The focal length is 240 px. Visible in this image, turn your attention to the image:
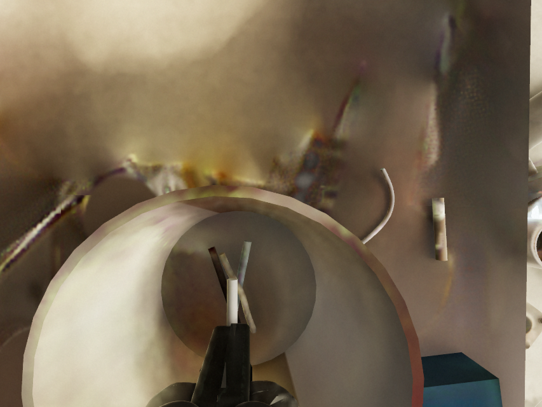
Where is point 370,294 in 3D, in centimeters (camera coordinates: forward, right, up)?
(8.1, 3.1, -2.9)

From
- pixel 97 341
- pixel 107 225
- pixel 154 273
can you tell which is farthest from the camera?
pixel 154 273

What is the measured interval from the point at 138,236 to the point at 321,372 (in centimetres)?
9.9

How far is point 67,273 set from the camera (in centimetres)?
6.2

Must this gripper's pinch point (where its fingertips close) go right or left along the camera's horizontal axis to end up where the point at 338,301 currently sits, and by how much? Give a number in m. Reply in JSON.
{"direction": "right", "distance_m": 0.045}

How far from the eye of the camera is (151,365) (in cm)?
11.0

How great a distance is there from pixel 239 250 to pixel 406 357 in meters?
0.09

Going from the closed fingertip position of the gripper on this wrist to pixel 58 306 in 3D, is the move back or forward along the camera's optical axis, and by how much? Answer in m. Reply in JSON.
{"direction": "back", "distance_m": 0.023}

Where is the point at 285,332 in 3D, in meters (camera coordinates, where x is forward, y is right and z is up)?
(0.143, 0.008, -0.075)

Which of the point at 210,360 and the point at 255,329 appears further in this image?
the point at 255,329

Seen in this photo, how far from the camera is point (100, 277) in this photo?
7.9 centimetres

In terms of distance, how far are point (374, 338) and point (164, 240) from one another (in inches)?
3.81

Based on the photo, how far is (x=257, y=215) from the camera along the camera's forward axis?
0.467 feet

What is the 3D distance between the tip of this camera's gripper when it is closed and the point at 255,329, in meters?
0.06

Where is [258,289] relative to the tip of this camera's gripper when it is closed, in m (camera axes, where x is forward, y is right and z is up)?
(0.055, 0.006, 0.004)

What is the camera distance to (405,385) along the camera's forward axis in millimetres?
72

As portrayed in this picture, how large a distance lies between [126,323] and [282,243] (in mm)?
86

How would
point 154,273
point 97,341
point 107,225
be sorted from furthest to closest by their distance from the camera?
point 154,273, point 97,341, point 107,225

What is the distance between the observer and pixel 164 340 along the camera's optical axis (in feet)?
0.42

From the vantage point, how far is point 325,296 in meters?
0.13

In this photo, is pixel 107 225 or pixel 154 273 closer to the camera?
pixel 107 225

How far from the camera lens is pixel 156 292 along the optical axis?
13.2 cm

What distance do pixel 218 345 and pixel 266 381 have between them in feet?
0.06

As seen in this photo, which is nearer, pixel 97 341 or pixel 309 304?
pixel 97 341

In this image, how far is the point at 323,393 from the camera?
0.342ft

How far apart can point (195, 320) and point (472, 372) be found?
0.15 m

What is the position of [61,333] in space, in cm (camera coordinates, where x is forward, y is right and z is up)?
(6.9, -6.3, -3.9)
